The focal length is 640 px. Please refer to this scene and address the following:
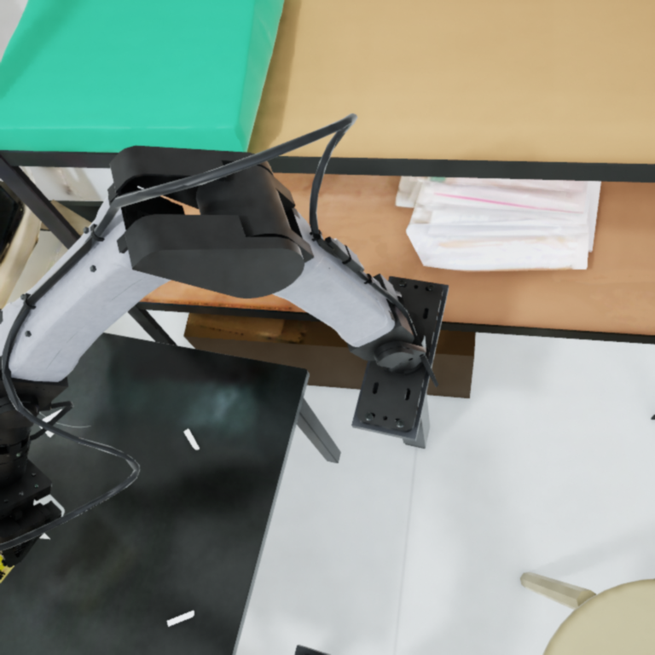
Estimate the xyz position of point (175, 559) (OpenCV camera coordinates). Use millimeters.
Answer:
(-183, 280, 766)

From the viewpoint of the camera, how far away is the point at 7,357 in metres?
0.495

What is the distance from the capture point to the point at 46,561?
2.598 ft

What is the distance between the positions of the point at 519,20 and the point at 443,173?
22.5 cm

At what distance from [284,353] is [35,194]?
500 mm

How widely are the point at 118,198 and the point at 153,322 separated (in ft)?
2.503

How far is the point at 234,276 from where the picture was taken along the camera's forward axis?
1.482 feet

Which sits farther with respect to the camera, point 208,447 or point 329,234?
point 329,234

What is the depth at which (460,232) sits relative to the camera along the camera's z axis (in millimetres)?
963

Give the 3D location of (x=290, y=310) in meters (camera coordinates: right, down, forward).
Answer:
(-0.058, -0.026, 0.992)

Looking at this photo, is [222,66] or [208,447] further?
[208,447]

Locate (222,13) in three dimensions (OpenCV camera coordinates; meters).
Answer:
(-0.113, -0.336, 0.680)

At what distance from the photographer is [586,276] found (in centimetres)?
94.9

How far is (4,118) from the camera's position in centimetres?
66.7

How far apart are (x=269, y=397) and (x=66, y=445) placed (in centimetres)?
28.1

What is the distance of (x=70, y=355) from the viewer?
0.516 metres

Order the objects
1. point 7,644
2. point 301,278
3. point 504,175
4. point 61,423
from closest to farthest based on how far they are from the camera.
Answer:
point 301,278 < point 504,175 < point 7,644 < point 61,423

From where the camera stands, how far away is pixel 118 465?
2.712 ft

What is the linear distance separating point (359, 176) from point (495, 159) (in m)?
0.471

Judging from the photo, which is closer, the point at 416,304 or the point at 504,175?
the point at 504,175

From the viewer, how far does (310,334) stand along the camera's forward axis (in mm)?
1078

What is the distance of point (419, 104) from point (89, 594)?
0.683m

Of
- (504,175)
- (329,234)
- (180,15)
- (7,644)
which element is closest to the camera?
(504,175)
